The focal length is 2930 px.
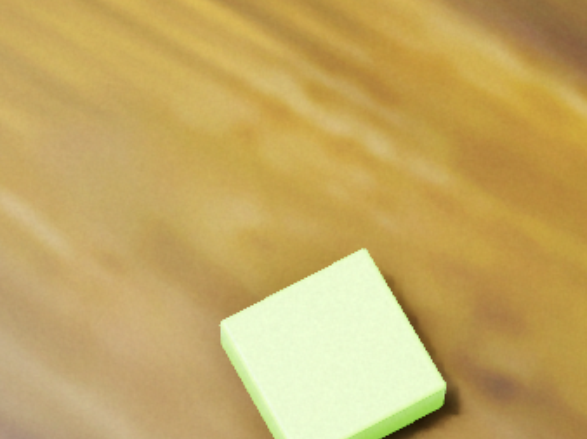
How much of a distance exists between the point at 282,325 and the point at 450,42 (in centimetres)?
6.3

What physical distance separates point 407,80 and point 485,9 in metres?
0.02

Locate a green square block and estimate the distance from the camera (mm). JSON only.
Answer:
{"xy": [336, 387], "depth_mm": 470}

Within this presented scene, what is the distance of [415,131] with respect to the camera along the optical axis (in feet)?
1.63

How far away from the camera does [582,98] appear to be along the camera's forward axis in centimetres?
50.0

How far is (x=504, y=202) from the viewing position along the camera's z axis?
1.617 feet

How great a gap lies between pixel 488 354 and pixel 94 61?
0.279 ft

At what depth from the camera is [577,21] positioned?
0.51 metres

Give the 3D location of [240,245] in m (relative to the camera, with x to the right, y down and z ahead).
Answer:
(-0.009, 0.004, 0.490)

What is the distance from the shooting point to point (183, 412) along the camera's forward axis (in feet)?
1.57

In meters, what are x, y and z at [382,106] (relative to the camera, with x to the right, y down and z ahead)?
(0.015, -0.019, 0.499)

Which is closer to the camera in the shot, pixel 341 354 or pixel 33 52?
pixel 341 354

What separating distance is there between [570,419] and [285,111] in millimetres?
72

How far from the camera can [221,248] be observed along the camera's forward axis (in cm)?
49.0

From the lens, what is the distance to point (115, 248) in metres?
0.49

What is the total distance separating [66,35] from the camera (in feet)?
1.65
